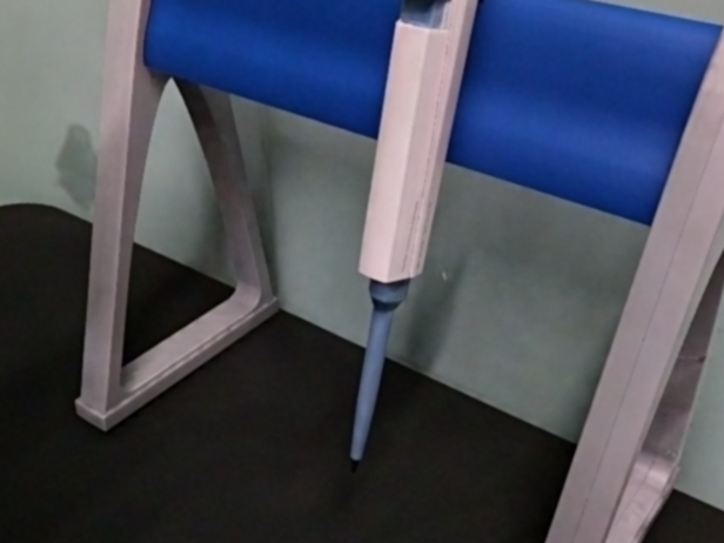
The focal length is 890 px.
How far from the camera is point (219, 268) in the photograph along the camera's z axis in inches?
26.07

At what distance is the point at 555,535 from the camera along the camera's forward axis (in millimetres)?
368

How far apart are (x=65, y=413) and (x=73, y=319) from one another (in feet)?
0.330

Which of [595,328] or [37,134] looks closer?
[595,328]

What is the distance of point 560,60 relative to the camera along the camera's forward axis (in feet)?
1.100

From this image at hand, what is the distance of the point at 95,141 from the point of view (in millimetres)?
683

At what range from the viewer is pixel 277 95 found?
40.5cm

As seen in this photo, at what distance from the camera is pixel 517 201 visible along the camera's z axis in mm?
487

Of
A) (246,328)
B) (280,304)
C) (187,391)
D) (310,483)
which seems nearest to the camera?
(310,483)

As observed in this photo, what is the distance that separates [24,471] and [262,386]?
0.504 ft

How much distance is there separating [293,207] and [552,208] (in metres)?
0.183

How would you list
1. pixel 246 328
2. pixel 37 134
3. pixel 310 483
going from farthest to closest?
pixel 37 134, pixel 246 328, pixel 310 483

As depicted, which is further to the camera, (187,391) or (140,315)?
(140,315)

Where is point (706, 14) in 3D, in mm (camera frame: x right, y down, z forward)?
(145, -107, 395)

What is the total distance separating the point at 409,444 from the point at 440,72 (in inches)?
10.01

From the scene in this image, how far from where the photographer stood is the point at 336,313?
0.608m

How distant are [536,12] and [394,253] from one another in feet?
0.339

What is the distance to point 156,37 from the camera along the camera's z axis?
0.435 metres

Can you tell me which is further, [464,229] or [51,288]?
[51,288]

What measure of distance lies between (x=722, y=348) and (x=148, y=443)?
316 mm

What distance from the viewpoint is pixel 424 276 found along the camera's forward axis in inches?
21.58

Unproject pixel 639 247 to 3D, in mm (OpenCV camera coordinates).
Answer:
(139, -11, 458)

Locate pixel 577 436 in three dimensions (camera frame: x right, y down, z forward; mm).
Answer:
(128, 99, 533)
